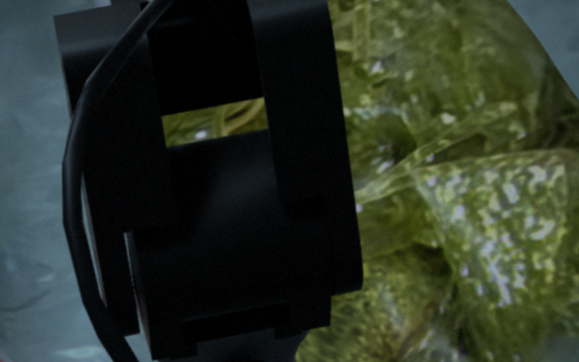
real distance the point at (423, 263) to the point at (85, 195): 3 feet
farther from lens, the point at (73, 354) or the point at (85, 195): The point at (73, 354)
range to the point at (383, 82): 6 feet
